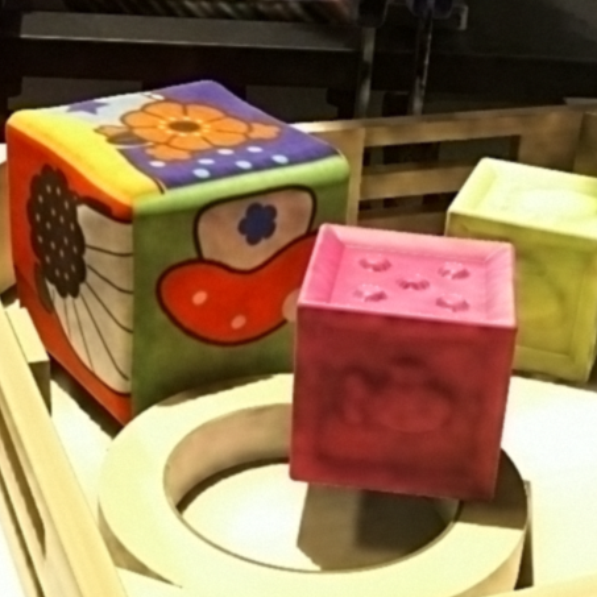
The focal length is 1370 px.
Q: How far away from the viewer does the pink block at pixel 440,340 sit? Tell me briefly.
A: 13.2 inches.
Q: How far is the point at 248,496 from where the picture was taken? Tell me briefly.
A: The depth is 15.0 inches.
Q: Compute the depth of the point at 3,273 in camera coordinates. Tell me briefly.
A: It's about 18.9 inches away.
